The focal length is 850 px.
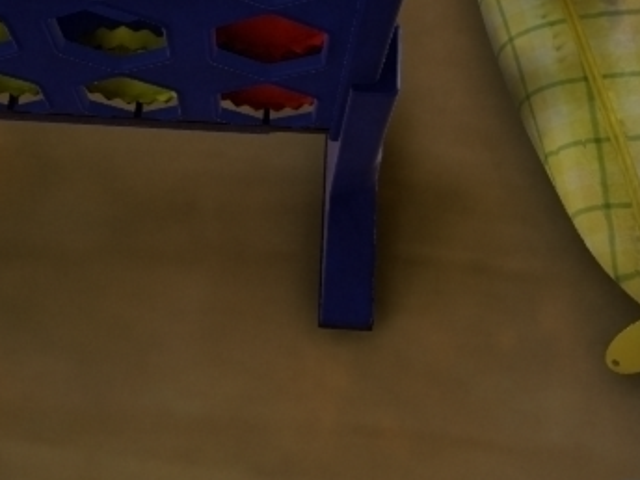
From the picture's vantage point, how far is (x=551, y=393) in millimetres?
264

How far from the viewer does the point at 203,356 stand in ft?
0.84

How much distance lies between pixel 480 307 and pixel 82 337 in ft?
0.40

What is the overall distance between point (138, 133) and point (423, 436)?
131mm

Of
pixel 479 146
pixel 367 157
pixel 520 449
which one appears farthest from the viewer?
pixel 479 146

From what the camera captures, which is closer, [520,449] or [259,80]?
[259,80]

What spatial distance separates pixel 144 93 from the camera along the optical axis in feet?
0.72

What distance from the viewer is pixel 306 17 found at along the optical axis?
0.17 meters

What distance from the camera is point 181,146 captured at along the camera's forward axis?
0.903ft

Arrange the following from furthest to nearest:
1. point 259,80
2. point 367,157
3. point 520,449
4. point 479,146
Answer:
point 479,146
point 520,449
point 367,157
point 259,80

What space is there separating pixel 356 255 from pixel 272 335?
3.6 cm

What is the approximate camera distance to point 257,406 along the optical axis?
0.26 metres

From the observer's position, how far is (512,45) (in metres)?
0.27

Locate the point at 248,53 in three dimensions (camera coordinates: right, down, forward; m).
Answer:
(-0.017, -0.044, 0.196)

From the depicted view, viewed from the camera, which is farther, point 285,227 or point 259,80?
point 285,227

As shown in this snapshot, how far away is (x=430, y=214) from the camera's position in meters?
0.28

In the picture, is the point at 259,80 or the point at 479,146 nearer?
the point at 259,80

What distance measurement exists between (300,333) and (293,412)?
24 mm

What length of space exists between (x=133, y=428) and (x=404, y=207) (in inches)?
4.30

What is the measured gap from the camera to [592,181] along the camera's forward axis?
0.25 m

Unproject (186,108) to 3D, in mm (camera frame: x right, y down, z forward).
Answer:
(-34, -34, 213)

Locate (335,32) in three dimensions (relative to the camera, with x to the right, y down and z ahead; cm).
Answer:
(0.3, -4.3, 17.4)

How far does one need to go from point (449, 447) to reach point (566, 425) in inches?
1.40
